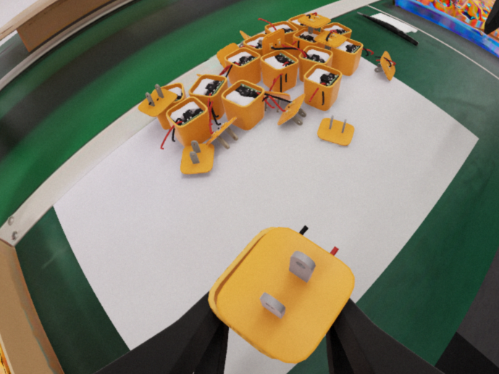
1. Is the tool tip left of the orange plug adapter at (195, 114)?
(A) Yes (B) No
B
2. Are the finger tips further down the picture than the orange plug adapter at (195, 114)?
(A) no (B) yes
B
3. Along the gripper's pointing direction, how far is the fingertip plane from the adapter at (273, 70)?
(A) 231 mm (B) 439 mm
A
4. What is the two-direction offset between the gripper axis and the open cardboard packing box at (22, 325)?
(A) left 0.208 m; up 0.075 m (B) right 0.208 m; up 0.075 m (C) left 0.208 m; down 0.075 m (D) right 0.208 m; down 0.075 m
C
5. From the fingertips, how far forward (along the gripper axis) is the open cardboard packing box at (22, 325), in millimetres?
14 mm
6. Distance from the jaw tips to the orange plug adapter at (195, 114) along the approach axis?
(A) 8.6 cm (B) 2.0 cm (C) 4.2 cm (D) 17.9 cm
D
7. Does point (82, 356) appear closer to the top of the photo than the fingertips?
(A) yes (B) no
B
